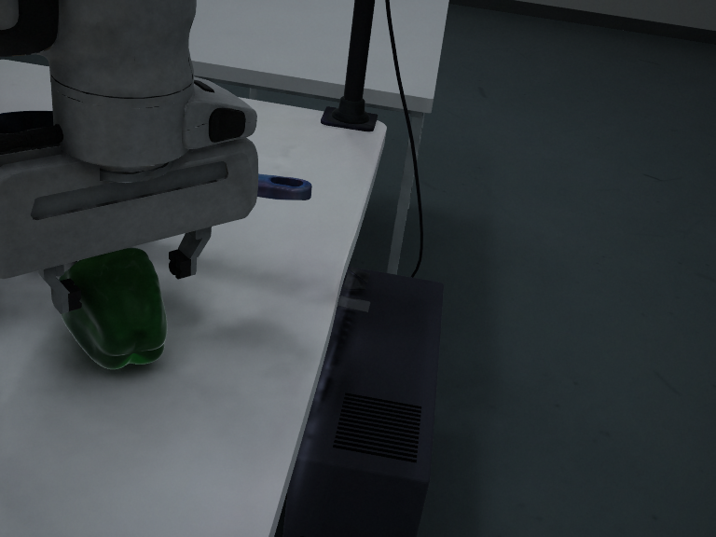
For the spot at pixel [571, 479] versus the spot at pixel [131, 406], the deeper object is the spot at pixel [571, 479].
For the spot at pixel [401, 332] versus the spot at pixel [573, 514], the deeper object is the spot at pixel [573, 514].
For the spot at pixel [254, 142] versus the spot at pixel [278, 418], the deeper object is the spot at pixel [254, 142].
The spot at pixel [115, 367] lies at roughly 57.8 cm from the camera.
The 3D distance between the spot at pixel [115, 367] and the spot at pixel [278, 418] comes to 12.7 cm.
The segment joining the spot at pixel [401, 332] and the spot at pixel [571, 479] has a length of 61.4 cm.
